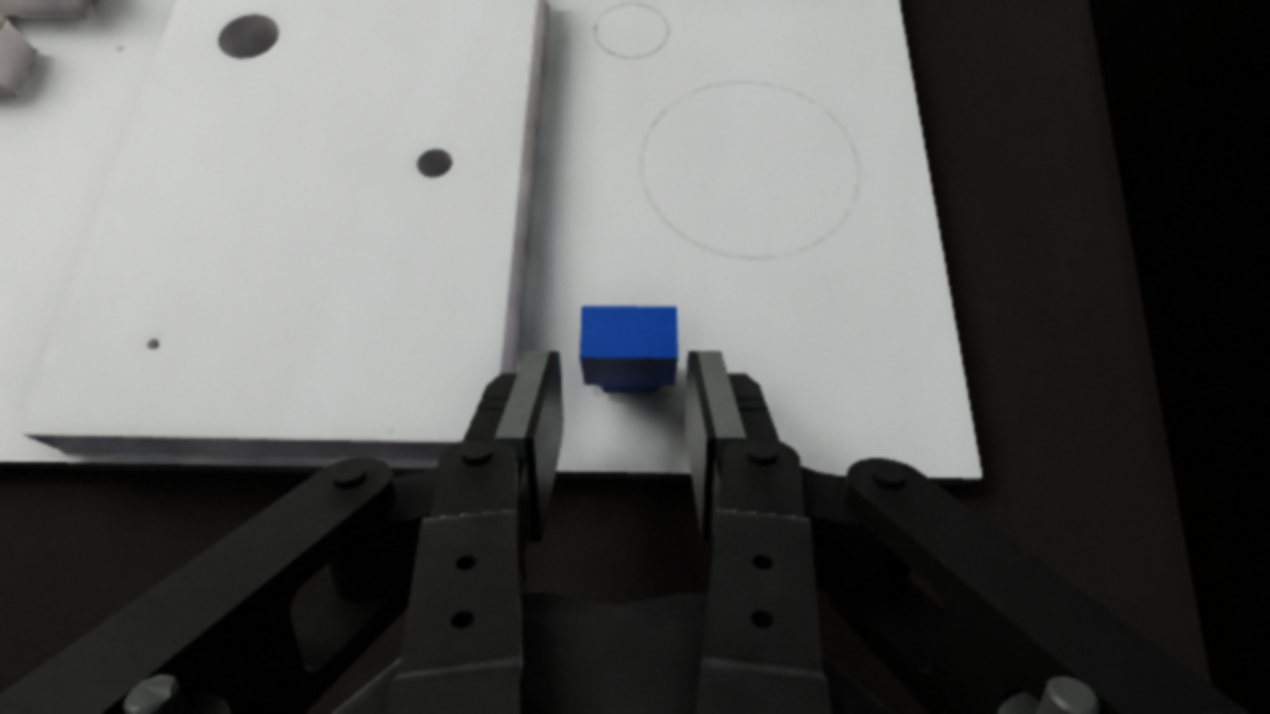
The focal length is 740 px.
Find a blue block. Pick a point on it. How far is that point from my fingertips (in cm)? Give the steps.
Where the fingertips would meet: at (623, 404), depth ~ 15.5 cm
Blue block: at (649, 338), depth ~ 15.8 cm
Ahead = object depth - fingertip depth = 15.8 - 15.5 = 0.3 cm
Right of the fingertips ~ 0.6 cm
Down from the fingertips ~ -1.4 cm
Total distance = sqrt(ahead**2 + right**2 + down**2) = sqrt(0.3**2 + 0.6**2 + (-1.4)**2) = 1.6 cm
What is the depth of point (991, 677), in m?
0.090
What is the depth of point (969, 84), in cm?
22.9
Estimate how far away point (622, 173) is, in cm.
20.7
